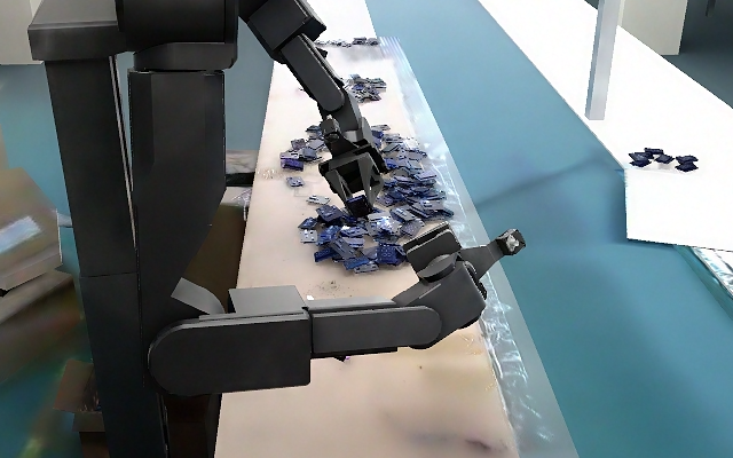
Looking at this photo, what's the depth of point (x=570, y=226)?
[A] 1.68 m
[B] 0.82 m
[A]
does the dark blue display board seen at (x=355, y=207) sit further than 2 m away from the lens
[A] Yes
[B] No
[B]
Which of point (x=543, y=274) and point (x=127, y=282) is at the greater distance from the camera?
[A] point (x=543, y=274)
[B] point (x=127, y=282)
[A]
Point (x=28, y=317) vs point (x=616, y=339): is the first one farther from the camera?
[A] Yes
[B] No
[A]
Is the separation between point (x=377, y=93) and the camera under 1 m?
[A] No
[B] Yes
[A]
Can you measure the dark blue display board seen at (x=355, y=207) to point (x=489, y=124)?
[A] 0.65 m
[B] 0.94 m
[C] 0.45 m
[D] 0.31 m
[B]
